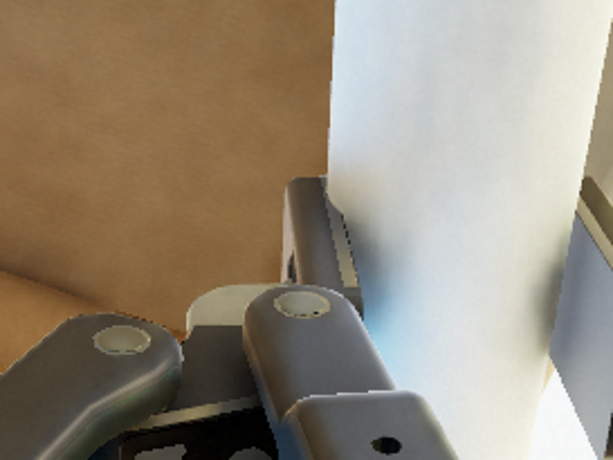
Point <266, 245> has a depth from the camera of 51.3 cm.
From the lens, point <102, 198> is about 50.6 cm away.
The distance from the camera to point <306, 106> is 48.5 cm.
